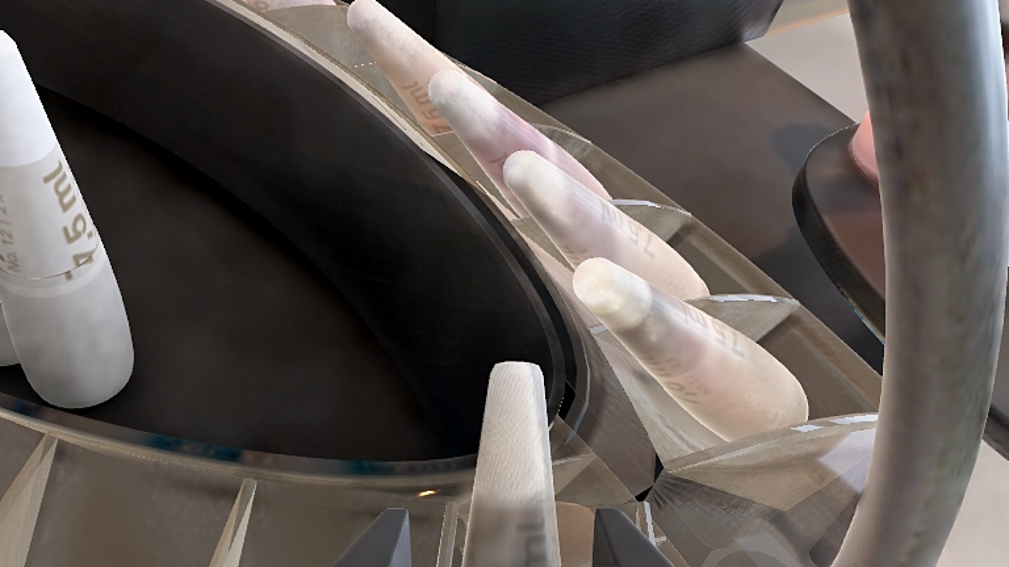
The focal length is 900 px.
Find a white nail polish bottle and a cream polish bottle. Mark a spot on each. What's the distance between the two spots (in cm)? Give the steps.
White nail polish bottle: at (44, 327), depth ≈ 17.8 cm
Cream polish bottle: at (727, 403), depth ≈ 19.2 cm
Offset across the image ≈ 14.0 cm
Depth offset = 19.2 - 17.8 = 1.4 cm
Total distance = √(offset across the image² + depth offset²) = √(14.0² + 1.4²) = 14.1 cm
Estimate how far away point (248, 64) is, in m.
0.25
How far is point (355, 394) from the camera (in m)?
0.21
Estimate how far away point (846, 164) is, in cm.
47.7
